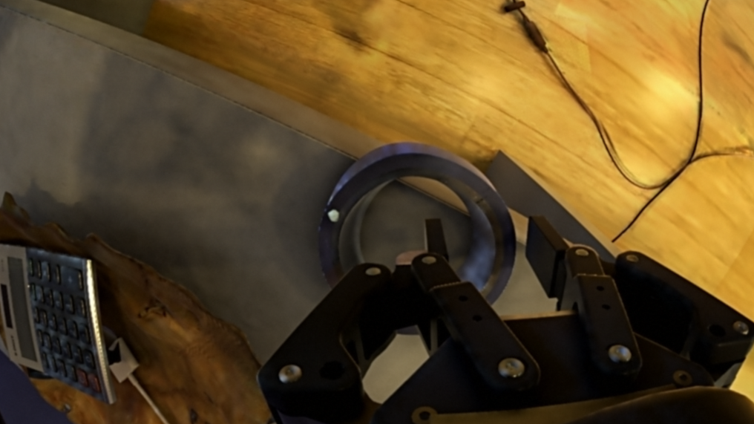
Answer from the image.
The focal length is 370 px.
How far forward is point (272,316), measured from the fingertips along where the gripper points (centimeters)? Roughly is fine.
3 centimeters
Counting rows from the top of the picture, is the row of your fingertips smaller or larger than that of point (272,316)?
smaller
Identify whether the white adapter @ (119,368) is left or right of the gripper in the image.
left
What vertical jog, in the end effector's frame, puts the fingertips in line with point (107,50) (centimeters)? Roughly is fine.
up: 11 centimeters
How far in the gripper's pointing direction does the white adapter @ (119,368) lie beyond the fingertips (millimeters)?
8 millimeters
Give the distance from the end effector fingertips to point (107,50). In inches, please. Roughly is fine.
10 inches
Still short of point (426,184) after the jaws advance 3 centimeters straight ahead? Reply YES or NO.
YES
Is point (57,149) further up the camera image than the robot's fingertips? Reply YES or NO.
YES
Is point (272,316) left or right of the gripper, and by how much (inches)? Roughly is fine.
left: 5 inches
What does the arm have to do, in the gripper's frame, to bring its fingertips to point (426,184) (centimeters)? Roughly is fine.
left: 2 centimeters; up: 1 centimeter; forward: 5 centimeters
